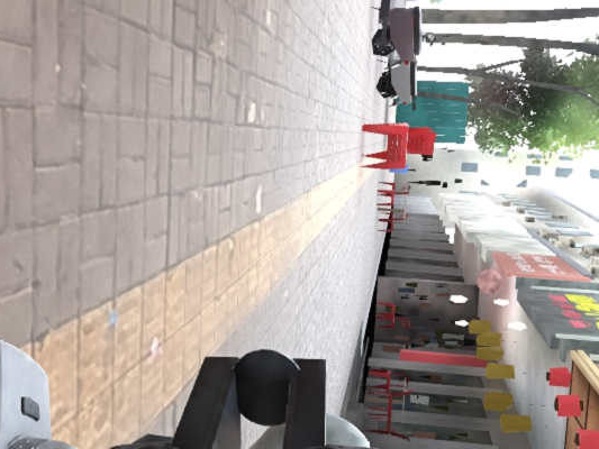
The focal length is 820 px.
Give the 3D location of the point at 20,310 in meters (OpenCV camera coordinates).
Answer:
(-0.465, 0.143, 1.357)

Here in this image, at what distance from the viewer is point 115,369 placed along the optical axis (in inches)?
72.66

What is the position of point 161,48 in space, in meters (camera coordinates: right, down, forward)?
(-0.344, -0.438, 2.030)

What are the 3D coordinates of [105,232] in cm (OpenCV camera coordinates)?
(-41.2, 1.8, 172.5)

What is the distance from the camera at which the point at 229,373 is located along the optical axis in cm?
15.3

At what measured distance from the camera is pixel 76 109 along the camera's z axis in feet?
5.035

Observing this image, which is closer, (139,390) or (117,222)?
(117,222)

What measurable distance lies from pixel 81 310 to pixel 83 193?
23.4 cm

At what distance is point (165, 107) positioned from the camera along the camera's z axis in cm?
210.1

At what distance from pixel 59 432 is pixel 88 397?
0.481ft

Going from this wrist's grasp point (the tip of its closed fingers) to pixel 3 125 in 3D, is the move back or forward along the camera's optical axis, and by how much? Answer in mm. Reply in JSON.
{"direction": "forward", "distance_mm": 1095}

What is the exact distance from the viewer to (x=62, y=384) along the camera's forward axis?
61.03 inches

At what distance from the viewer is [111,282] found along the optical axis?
1.786 m

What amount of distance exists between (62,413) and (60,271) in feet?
0.924

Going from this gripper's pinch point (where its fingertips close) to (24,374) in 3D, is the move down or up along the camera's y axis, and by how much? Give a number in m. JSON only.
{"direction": "down", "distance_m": 0.041}

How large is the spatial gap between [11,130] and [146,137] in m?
0.685

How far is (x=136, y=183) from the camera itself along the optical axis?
1909mm

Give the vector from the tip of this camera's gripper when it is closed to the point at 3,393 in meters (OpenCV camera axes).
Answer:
(-0.135, 0.045, 0.225)

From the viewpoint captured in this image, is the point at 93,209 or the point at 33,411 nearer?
the point at 33,411

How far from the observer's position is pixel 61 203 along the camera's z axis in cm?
149.1

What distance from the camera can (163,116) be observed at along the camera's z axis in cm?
208.6

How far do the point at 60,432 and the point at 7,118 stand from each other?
0.632 metres

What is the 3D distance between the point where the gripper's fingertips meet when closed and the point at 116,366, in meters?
1.762

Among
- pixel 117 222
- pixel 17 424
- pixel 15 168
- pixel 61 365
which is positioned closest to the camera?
pixel 17 424

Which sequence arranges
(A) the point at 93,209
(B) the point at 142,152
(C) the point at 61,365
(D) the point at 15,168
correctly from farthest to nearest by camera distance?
(B) the point at 142,152, (A) the point at 93,209, (C) the point at 61,365, (D) the point at 15,168

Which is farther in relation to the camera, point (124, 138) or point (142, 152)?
point (142, 152)

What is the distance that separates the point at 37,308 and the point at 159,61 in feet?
2.690
